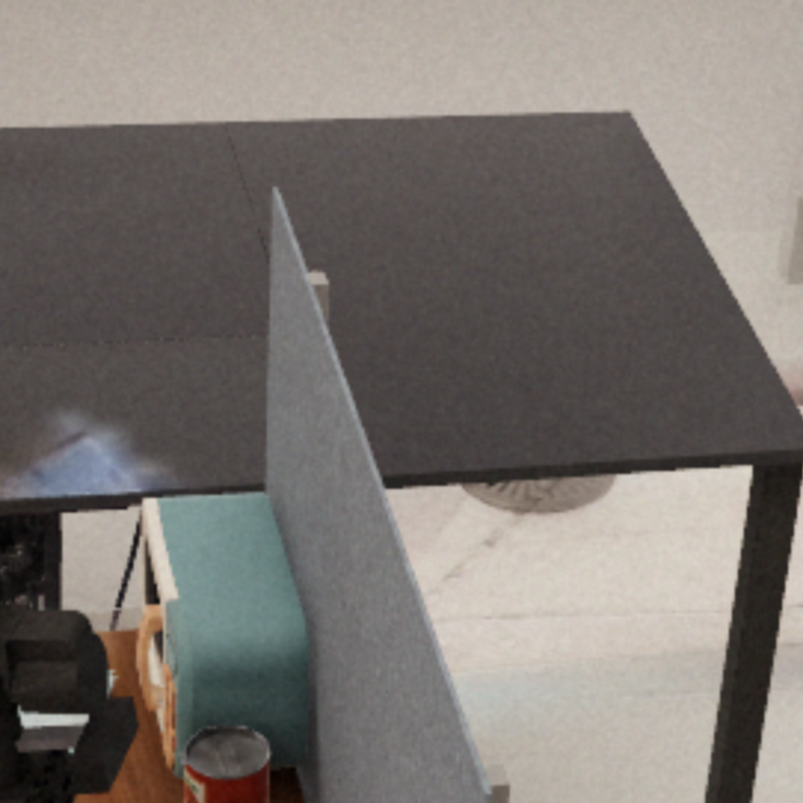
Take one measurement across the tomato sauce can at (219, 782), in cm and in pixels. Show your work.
Physical span: about 6.6 cm
Endpoints: (183, 784), (269, 780)
Apparent span = sqrt((269 - 183)^2 + (784 - 780)^2) = 86 px
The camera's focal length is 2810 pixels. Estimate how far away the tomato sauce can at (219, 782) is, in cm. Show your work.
Depth = focal length * physical span / apparent span = 2810 * 6.6 / 86 = 215.7 cm
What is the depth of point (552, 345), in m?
2.819
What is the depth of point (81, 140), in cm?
305.8
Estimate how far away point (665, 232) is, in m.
3.036
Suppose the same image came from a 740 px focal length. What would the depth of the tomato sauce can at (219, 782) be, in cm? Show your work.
Depth = focal length * physical span / apparent span = 740 * 6.6 / 86 = 56.8 cm
